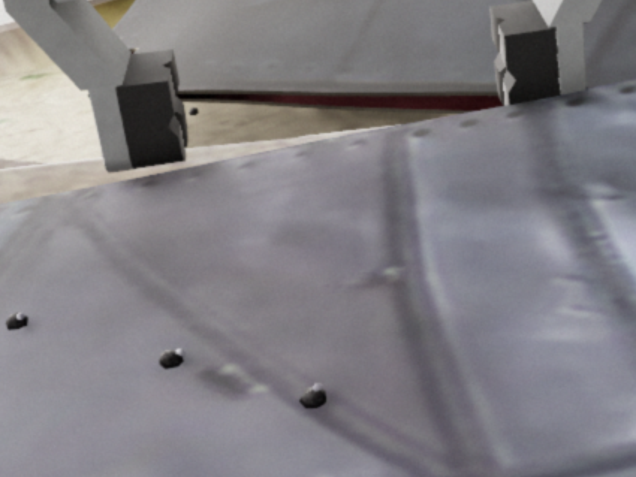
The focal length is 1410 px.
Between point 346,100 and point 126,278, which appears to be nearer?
point 126,278

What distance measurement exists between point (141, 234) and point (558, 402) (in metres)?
0.096

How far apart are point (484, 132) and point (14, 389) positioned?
9.8cm

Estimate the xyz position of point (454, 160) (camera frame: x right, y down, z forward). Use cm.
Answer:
(2.3, -1.3, 23.6)

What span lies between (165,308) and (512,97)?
0.279 ft

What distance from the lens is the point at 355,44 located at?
1.251 ft

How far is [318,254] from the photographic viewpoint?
0.211 m

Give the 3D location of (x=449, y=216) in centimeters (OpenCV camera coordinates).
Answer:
(2.0, -0.3, 21.5)

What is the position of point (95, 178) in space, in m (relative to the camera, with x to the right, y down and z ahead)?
(-0.048, -0.013, 0.307)

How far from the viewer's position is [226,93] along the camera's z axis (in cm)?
39.2

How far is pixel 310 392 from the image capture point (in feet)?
0.556

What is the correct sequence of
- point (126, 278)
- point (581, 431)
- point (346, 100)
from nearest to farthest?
point (581, 431)
point (126, 278)
point (346, 100)

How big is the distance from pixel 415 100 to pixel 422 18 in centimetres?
2.5

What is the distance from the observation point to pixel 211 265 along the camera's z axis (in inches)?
8.50

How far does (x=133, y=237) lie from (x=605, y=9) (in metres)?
0.164

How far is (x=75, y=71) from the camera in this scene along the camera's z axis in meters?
0.251

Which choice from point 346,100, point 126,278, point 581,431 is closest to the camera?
point 581,431

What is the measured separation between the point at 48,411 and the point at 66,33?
0.287 feet

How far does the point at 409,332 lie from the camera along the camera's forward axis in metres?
0.183

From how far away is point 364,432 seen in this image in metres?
0.162

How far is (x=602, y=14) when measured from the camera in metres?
0.348

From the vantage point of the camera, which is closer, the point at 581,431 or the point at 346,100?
the point at 581,431
